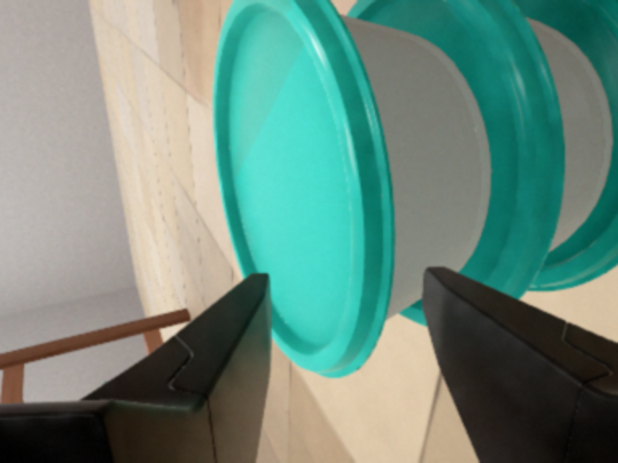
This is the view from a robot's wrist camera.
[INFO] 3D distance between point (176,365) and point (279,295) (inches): 5.6
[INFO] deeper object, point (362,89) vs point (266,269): point (266,269)
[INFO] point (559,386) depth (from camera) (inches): 2.4
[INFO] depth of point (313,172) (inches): 6.0
